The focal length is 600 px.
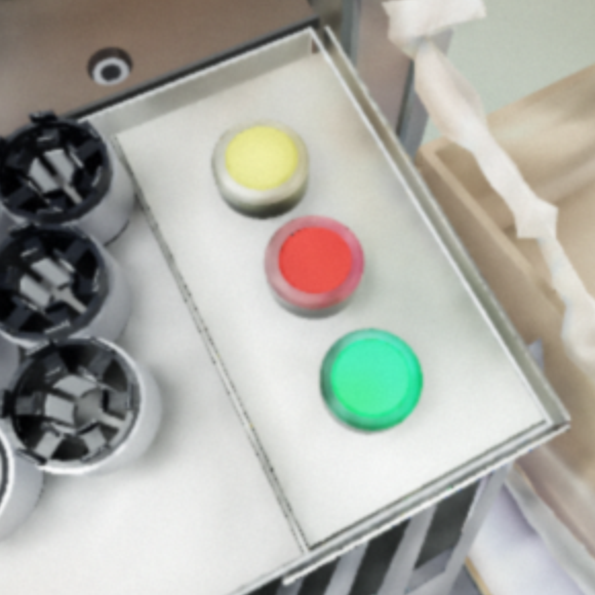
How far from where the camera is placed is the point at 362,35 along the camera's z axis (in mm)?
242

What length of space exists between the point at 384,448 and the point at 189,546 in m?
0.061

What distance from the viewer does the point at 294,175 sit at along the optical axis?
0.186 m

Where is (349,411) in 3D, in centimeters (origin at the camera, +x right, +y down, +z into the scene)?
(1.5, 3.1, 16.3)

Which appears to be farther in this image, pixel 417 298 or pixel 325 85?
pixel 325 85

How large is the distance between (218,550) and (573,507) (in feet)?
0.541

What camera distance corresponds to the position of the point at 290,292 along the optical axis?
0.174 metres

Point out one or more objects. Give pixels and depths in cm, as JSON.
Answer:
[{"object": "empty stator core", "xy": [103, 187], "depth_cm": 17.5}, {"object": "yellow button", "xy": [263, 169], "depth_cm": 18.6}]

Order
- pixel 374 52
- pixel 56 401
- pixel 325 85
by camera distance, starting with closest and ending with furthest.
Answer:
pixel 56 401 → pixel 325 85 → pixel 374 52

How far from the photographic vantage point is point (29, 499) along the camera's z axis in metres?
0.162

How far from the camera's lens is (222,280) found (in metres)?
0.189

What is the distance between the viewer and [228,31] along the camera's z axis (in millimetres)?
202

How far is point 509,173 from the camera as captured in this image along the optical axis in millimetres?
172

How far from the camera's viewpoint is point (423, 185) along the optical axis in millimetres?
183

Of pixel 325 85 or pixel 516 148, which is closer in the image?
pixel 325 85

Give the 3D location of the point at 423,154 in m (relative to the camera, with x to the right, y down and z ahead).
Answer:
(0.042, -0.047, 0.199)

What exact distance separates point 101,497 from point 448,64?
16.4 cm

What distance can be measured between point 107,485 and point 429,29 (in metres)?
0.159
